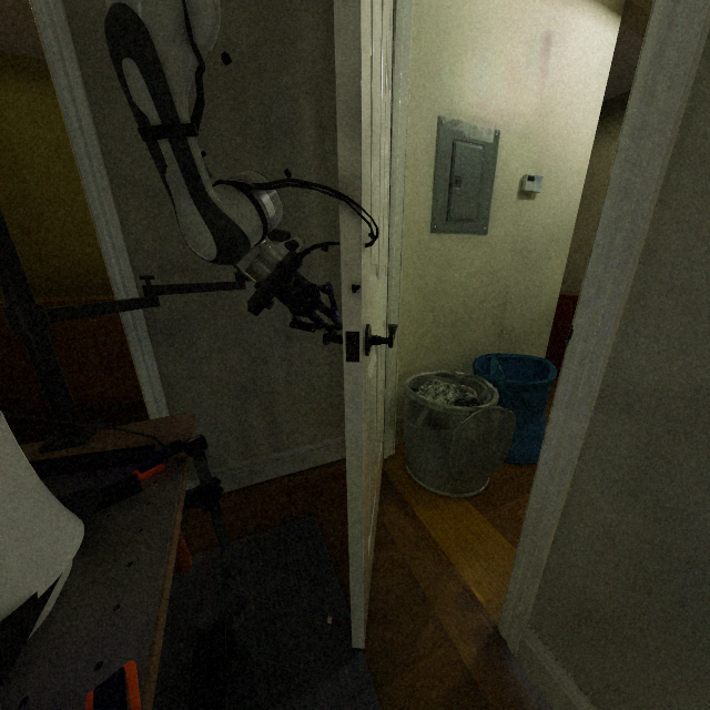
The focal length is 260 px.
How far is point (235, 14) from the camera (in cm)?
84.9
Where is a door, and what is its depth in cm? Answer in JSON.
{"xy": [365, 335], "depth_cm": 50.0}
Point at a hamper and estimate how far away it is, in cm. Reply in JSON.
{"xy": [447, 454], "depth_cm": 123.5}
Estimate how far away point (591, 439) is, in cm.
51.3
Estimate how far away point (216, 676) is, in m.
0.66
